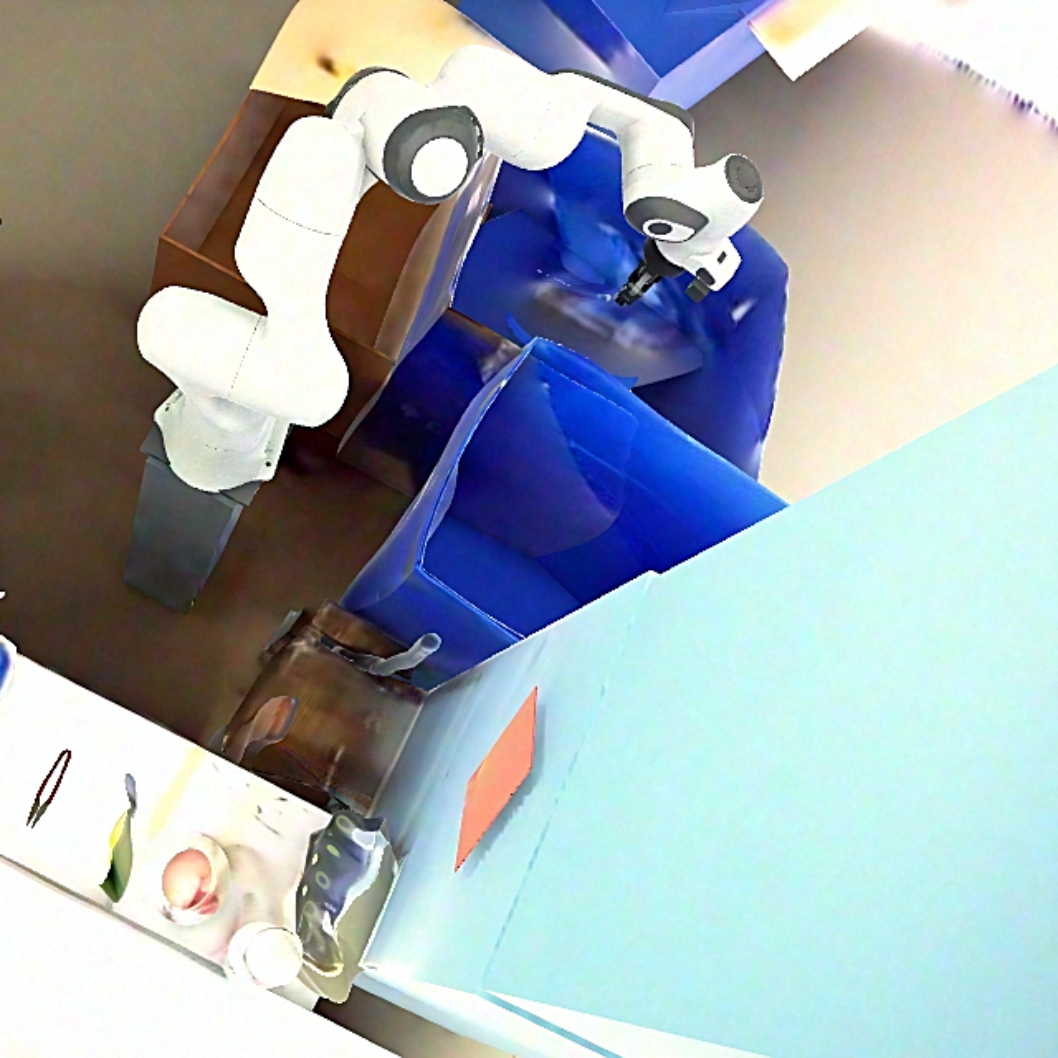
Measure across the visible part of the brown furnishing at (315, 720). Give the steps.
Real span: about 29.4 cm
Opposite edges: (286, 780), (365, 621)
Span in pixels = sqrt((365 - 286)^2 + (780 - 621)^2) = 178 px
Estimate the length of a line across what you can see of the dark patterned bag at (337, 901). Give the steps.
Real span: about 22.6 cm
Opposite edges: (310, 991), (364, 818)
Span in pixels = sqrt((364 - 310)^2 + (991 - 818)^2) = 181 px
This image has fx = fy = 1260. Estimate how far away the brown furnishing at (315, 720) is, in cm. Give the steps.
Distance from the camera = focal length * real span / span in pixels = 1260 * 29.4 / 178 = 208.1 cm
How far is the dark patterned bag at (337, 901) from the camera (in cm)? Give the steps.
Distance from the camera = focal length * real span / span in pixels = 1260 * 22.6 / 181 = 157.3 cm
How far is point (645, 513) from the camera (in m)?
2.314
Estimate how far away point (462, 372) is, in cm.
219.6
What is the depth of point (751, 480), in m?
2.106
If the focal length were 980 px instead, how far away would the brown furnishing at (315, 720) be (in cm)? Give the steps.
Distance from the camera = focal length * real span / span in pixels = 980 * 29.4 / 178 = 161.9 cm
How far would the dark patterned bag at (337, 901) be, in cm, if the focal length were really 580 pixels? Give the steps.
Distance from the camera = focal length * real span / span in pixels = 580 * 22.6 / 181 = 72.4 cm
